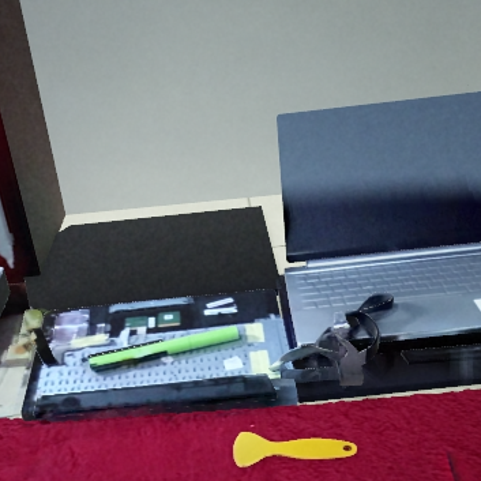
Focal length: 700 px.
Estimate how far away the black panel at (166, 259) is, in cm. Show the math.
Real size ≈ 37.8 cm
Endpoints: (42, 271), (272, 250)
Size in pixels = √((272 − 42)² + (271 − 250)²) = 231 px
Depth = focal length × real size ÷ size in pixels = 700 × 37.8 ÷ 231 = 114.5 cm
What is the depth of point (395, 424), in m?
0.77
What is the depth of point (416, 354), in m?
0.85
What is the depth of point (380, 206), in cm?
101.3
